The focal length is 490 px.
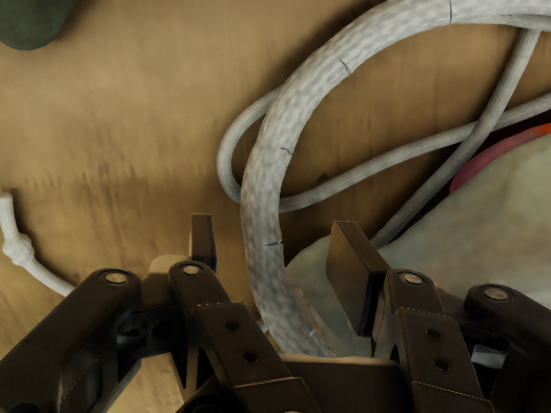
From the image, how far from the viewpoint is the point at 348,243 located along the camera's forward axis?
0.159 metres

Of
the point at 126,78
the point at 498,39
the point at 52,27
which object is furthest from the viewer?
the point at 498,39

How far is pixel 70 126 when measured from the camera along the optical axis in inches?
6.78

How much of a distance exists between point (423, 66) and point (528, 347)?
0.106 metres

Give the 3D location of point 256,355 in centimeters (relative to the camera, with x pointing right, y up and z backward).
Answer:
(-0.4, -2.7, -9.1)

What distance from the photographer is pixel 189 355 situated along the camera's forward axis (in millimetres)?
108

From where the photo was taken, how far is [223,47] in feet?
0.567

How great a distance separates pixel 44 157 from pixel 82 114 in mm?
23

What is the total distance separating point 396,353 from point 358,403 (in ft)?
0.071

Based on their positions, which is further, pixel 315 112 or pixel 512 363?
pixel 315 112

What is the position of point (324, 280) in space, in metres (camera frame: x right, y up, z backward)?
(0.017, -0.028, -0.193)

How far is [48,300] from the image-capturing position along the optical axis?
0.198 meters

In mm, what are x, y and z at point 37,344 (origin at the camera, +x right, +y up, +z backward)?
(-47, -27, -91)

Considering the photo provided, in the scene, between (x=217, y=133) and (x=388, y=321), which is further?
(x=217, y=133)

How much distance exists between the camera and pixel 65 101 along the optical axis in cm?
16.8

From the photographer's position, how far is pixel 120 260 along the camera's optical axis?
7.74 inches

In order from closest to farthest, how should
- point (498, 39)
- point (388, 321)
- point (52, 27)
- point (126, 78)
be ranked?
1. point (388, 321)
2. point (52, 27)
3. point (126, 78)
4. point (498, 39)

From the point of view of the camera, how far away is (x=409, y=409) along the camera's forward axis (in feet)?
0.295

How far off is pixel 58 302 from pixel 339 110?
13.8cm

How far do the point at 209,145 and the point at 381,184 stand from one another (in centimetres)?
6.9

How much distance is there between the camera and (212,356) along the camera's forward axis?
92 mm

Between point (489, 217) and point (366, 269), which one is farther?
point (489, 217)

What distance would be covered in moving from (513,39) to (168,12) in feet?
0.396
